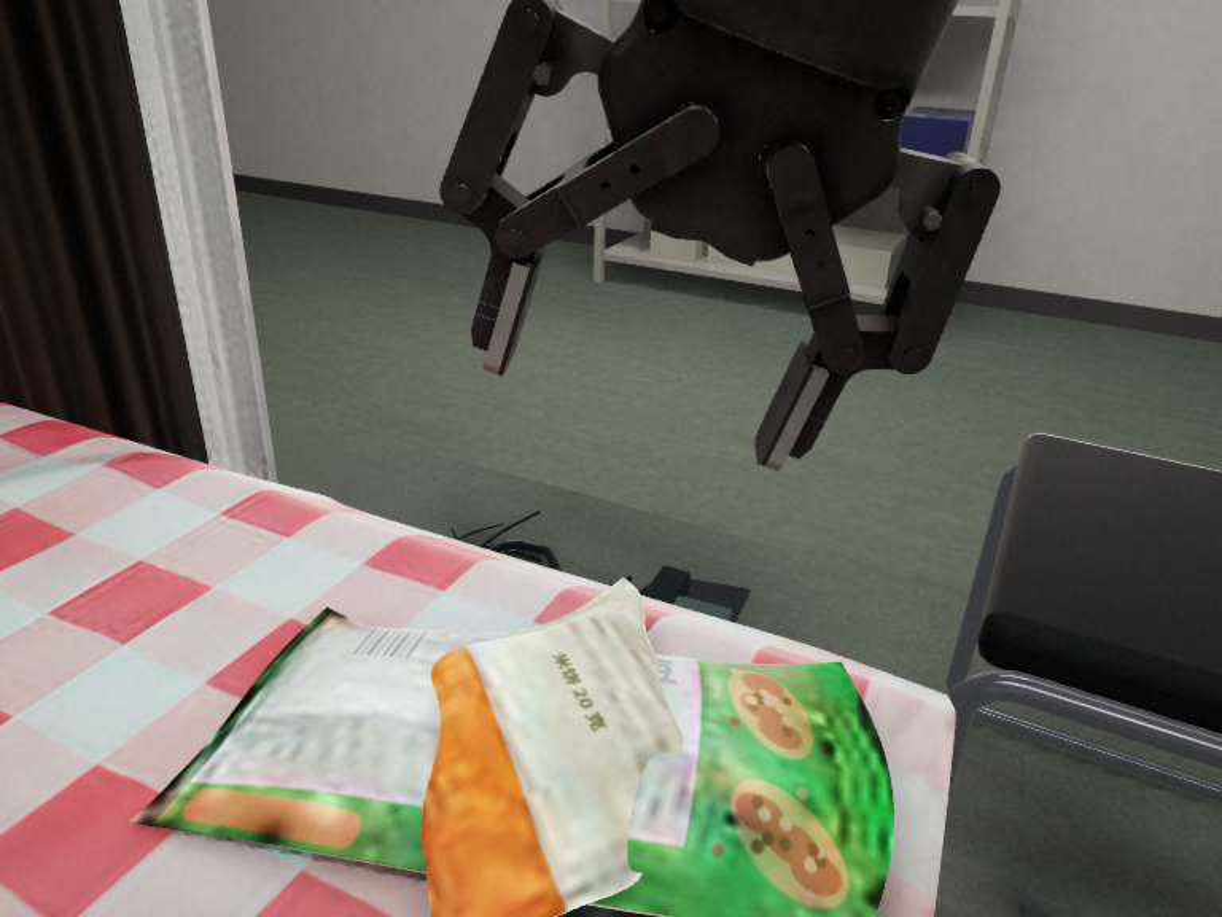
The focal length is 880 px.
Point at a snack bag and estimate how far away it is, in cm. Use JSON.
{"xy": [724, 804], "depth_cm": 23.2}
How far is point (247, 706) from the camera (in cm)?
29.0
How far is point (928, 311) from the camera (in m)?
0.249
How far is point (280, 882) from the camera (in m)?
0.236
